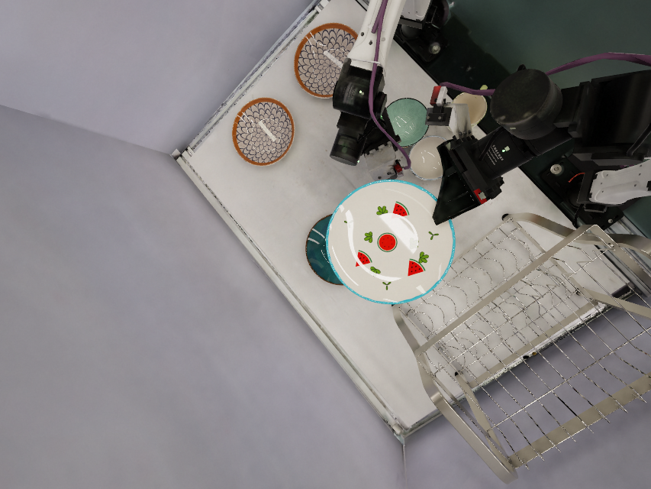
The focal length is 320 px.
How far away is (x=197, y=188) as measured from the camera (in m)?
1.062

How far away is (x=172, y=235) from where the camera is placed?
2.463ft

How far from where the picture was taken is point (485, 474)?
72.6 centimetres

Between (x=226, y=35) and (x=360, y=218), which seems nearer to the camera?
(x=360, y=218)

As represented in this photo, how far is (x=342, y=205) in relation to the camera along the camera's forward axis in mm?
549

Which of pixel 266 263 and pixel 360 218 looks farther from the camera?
pixel 266 263

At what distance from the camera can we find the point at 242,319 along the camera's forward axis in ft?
2.470

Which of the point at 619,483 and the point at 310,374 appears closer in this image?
the point at 619,483

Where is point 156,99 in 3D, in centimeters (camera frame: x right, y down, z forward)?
(-46.5, -39.7, 84.4)

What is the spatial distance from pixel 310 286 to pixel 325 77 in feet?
2.067

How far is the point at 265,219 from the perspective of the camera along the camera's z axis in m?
1.015

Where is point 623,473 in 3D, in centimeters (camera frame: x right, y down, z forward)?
(48.5, 37.4, 55.7)

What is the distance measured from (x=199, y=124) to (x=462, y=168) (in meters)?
0.920

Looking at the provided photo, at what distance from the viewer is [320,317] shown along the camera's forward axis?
1.006m

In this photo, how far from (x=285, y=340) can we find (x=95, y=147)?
2.218 ft

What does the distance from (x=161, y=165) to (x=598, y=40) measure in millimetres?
1208

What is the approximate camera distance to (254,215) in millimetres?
1021
